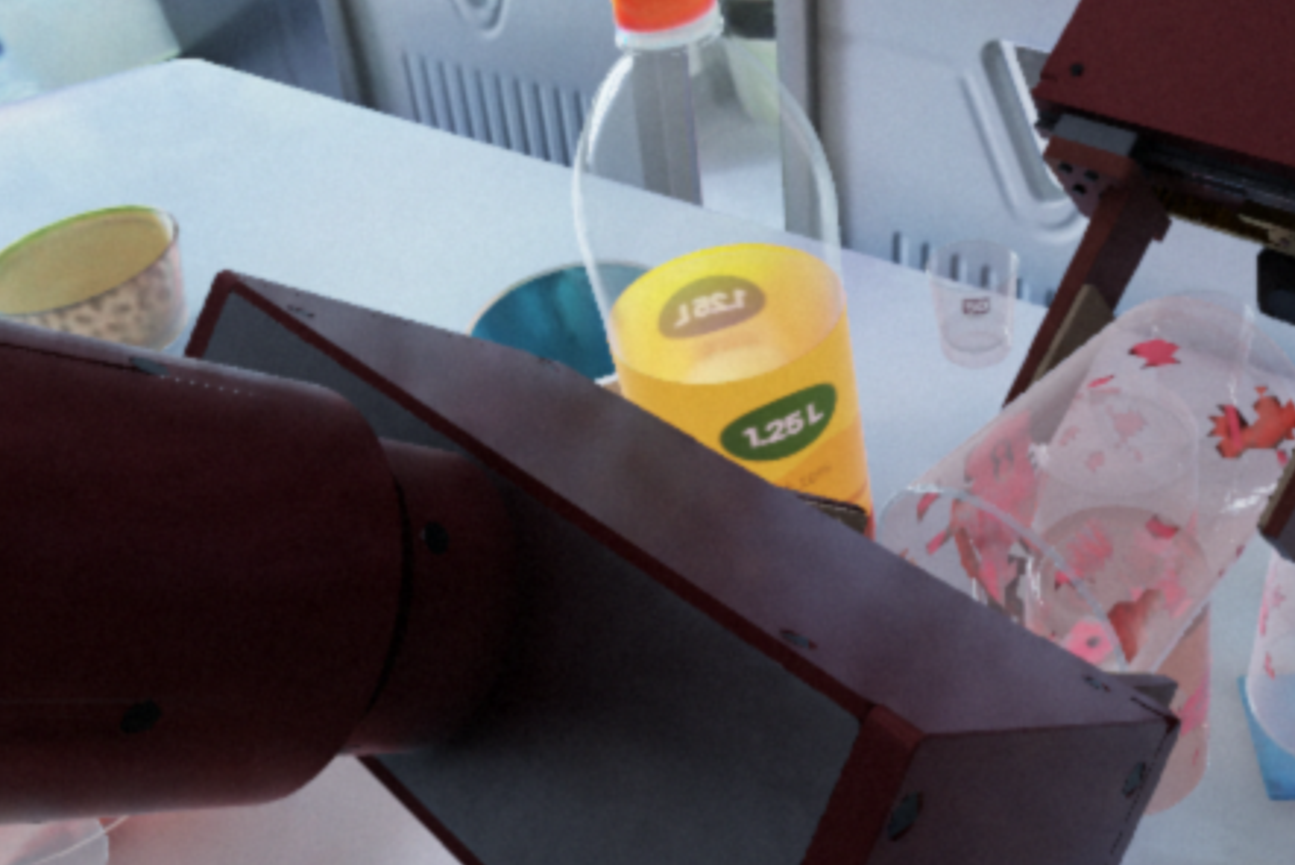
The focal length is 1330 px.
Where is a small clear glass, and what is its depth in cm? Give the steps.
Location: (971, 306)
Opposite edges: (972, 237), (972, 369)
Size in the image = 369 − 237 = 132 px
Actual size ≈ 6.7 cm
Depth = focal length × actual size ÷ size in the image = 1330 × 6.7 ÷ 132 = 67.5 cm
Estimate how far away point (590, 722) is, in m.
0.146
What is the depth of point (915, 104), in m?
0.738
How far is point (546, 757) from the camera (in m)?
0.148
